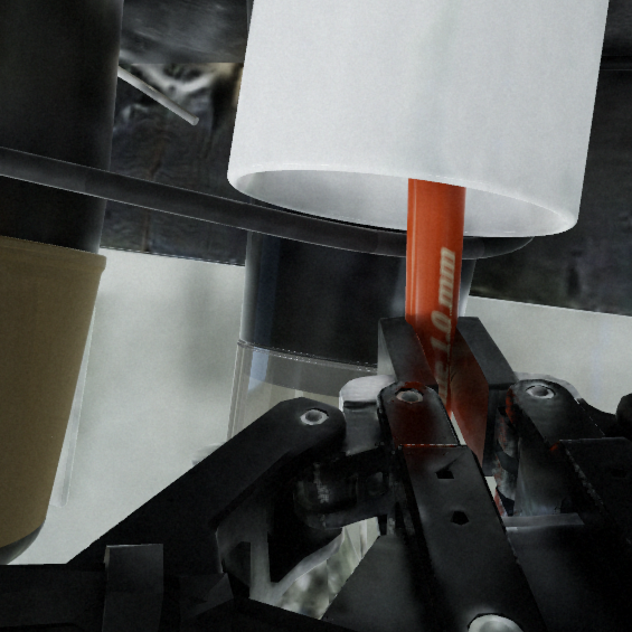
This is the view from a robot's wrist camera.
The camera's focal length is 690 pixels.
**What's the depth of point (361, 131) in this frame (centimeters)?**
approx. 12.3 cm

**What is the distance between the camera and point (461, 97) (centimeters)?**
approx. 12.2 cm

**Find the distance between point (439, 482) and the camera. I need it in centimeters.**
approx. 9.6 cm

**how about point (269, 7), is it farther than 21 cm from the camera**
nope

